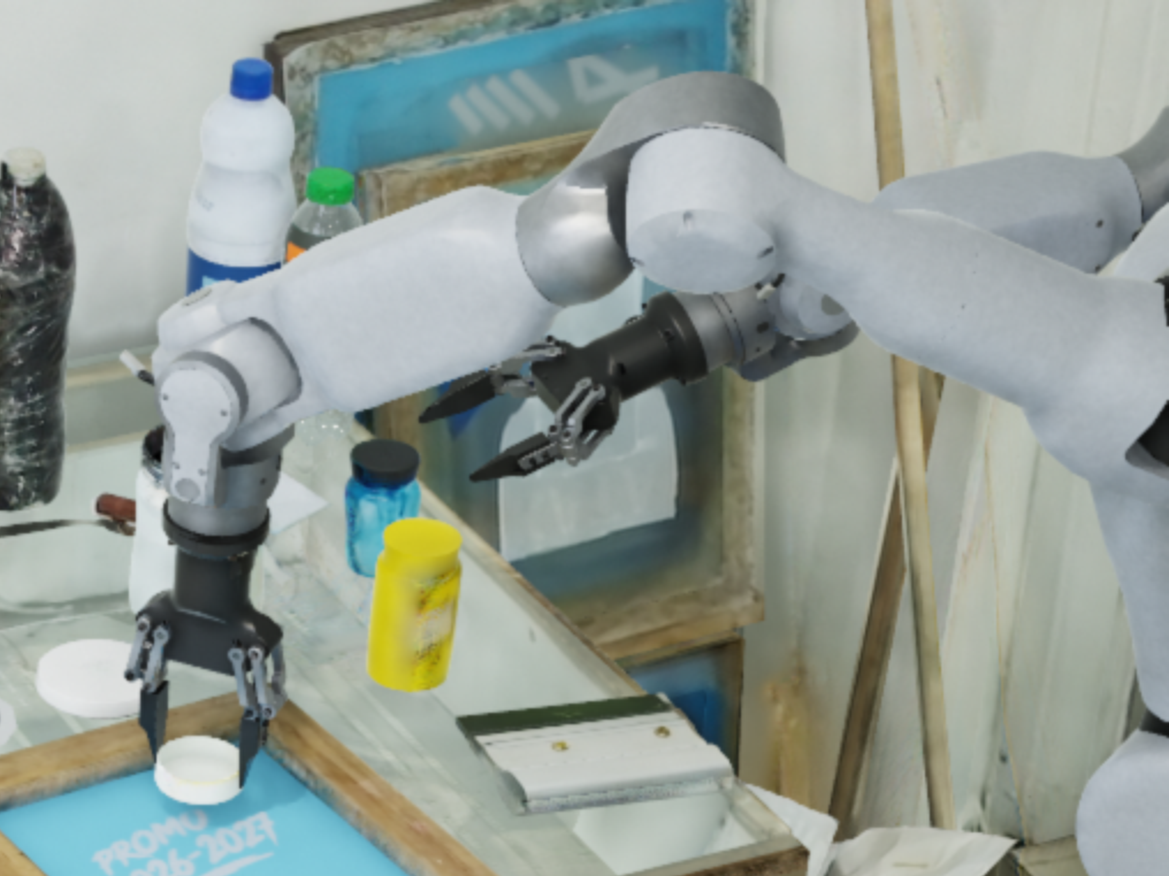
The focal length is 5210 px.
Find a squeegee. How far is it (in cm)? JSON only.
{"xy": [654, 743], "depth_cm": 350.9}
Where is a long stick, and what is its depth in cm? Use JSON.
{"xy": [903, 375], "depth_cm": 429.6}
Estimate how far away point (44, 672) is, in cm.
354.0
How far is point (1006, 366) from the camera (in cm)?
308.0
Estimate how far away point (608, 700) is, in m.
3.57
